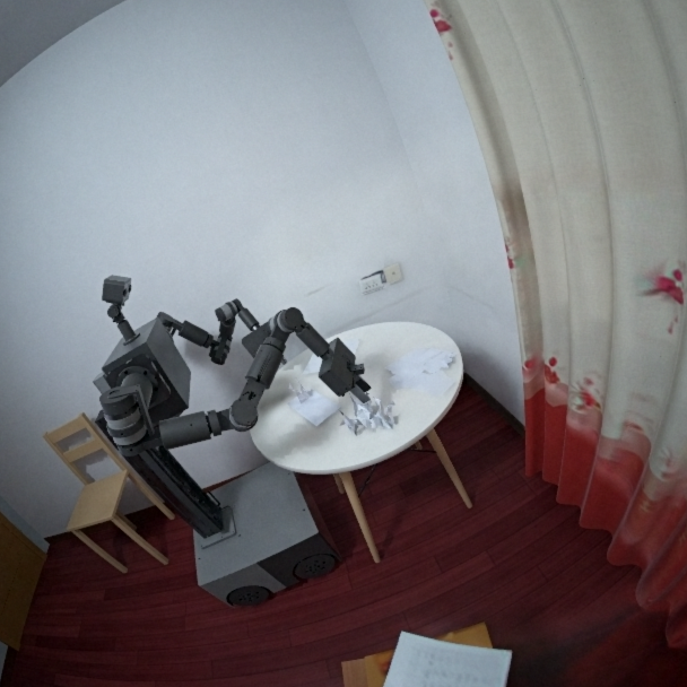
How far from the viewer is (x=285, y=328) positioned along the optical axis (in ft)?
2.946

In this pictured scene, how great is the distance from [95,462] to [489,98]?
2624 mm

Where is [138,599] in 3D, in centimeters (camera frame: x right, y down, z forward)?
(-117.2, 147.5, 139.1)

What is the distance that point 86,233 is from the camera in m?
1.289

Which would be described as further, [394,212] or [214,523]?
[394,212]

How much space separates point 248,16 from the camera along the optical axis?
106.5 cm

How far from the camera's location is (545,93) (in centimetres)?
51.8

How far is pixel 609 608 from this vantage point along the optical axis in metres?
0.733

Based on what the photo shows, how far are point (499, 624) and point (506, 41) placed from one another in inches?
69.79

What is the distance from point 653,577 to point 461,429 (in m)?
1.288

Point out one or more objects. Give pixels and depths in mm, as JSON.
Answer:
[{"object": "white paper sheet", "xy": [320, 405], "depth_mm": 1167}]

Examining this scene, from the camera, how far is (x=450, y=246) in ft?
5.185

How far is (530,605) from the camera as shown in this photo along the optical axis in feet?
2.975

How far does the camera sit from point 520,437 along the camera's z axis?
160.8 cm

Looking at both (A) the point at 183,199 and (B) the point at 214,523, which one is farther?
(A) the point at 183,199

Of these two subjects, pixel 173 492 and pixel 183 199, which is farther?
pixel 183 199

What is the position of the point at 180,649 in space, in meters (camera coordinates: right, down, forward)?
(-0.779, 1.471, 1.097)

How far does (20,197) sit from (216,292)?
3.946 ft
